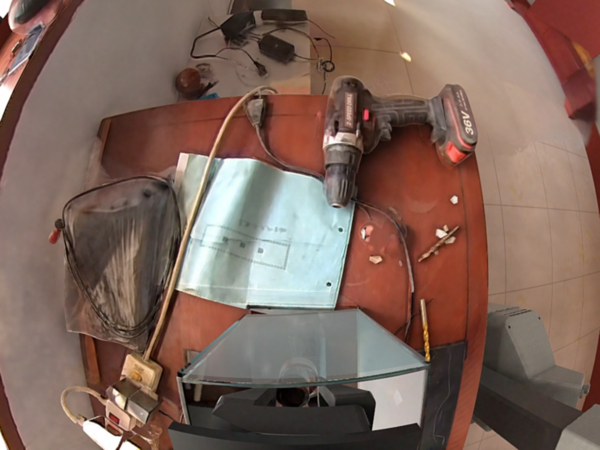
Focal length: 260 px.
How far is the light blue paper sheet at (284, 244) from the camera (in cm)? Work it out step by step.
Actual size ≈ 20.2 cm
Endpoints: (195, 219), (344, 261)
Apparent size = √((344 − 195)² + (261 − 219)²) = 155 px
Distance from the camera = focal length × actual size / apparent size = 260 × 20.2 / 155 = 33.9 cm
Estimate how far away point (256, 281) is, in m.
0.327
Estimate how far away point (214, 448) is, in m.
0.073
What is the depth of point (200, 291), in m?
0.324
